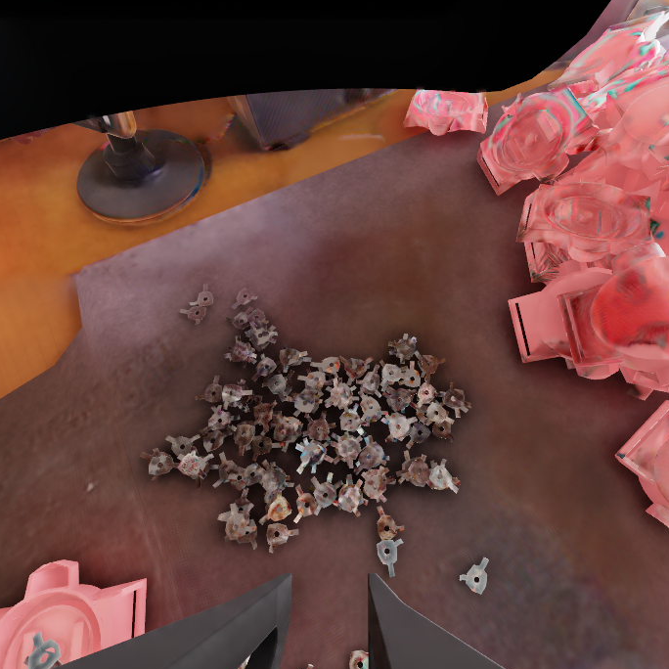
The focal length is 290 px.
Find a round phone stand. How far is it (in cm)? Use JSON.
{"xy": [151, 156], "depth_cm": 18.4}
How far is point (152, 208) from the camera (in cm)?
18.0
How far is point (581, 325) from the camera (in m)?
0.120
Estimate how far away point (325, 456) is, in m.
0.134
